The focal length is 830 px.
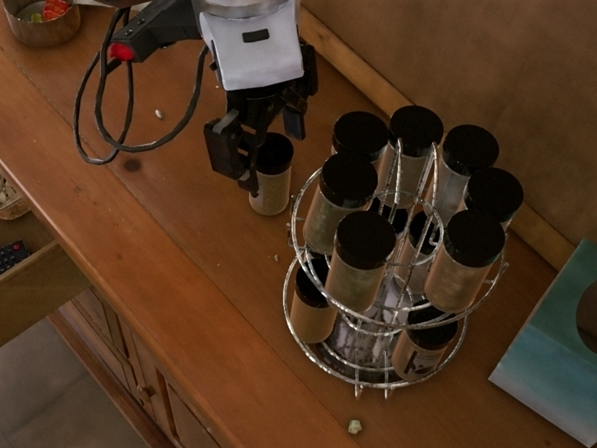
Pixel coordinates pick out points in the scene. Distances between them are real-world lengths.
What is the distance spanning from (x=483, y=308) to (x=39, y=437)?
109.1 centimetres

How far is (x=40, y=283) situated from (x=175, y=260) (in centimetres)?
26.6

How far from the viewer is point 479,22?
31.31 inches

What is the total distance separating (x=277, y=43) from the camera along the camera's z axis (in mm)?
638

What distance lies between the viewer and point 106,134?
67.2 centimetres

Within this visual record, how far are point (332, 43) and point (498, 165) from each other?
25.6 centimetres

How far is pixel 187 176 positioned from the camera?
2.991 feet

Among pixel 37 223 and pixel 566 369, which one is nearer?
pixel 566 369

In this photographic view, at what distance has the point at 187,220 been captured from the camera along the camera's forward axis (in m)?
0.88

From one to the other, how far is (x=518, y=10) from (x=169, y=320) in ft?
1.45

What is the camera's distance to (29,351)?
5.627 ft

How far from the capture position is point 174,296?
83.4 cm

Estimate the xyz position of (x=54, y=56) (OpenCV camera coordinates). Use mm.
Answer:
(-288, -198, 990)

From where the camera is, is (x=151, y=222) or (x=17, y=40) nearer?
(x=151, y=222)

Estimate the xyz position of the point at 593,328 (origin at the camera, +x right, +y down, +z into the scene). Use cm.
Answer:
(29.6, 10.5, 82.7)

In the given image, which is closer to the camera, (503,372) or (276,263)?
(503,372)

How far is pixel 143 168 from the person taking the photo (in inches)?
35.97
